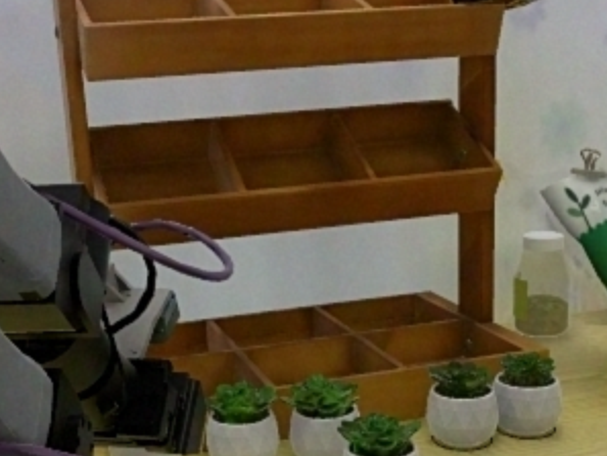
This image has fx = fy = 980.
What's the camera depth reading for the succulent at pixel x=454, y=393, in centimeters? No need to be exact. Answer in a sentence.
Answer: It's roughly 83 centimeters from the lens.
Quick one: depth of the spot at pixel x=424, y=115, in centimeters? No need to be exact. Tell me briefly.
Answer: Depth: 105 centimeters.
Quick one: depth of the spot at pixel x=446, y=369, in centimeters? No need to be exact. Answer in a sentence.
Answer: It's 87 centimeters away.
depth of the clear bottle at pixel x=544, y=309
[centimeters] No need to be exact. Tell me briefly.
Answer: Somewhere near 113 centimeters.
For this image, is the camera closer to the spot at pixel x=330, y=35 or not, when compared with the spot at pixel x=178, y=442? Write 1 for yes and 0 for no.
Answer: 0
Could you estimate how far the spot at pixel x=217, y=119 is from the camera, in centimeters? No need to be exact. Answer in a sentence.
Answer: It's roughly 97 centimeters from the lens.
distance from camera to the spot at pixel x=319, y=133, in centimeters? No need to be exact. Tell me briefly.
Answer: Depth: 102 centimeters.
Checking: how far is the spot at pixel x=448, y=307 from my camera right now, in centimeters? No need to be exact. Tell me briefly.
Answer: Somewhere near 110 centimeters.
